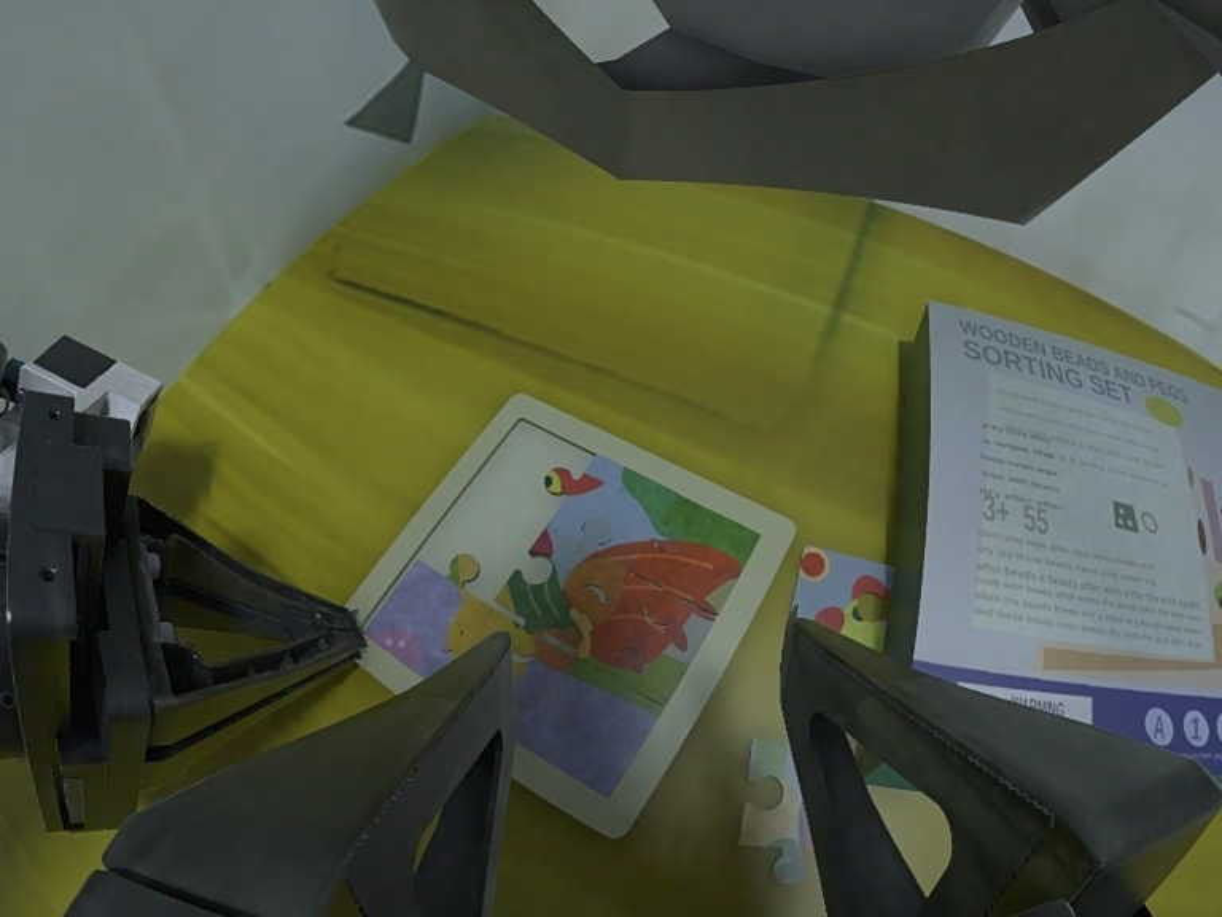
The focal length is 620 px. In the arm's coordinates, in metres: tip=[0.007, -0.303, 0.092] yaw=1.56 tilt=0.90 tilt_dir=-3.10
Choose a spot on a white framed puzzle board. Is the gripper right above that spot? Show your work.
White framed puzzle board: pixel (509, 500)
Where the gripper would land: (652, 708)
Offset right in the picture ~ -0.044 m
Offset up in the picture ~ 0.068 m
Picture right, in the arm's axes = (cos(yaw), sin(yaw)) = (cos(1.56), sin(1.56)) = (0.011, 1.000)
Picture up, in the arm's axes = (-sin(yaw), cos(yaw)) = (-1.000, 0.011)
Move = offset right * picture right + offset up * picture up = -0.044 * (0.011, 1.000) + 0.068 * (-1.000, 0.011) = (-0.068, -0.043) m
New position = tip + move = (0.007, -0.303) + (-0.068, -0.043) = (-0.061, -0.346) m
Length of the move = sqrt((-0.068)**2 + (-0.043)**2) = 0.080 m
Lined up (within 0.02 m)? 0.080 >= 0.02, so no
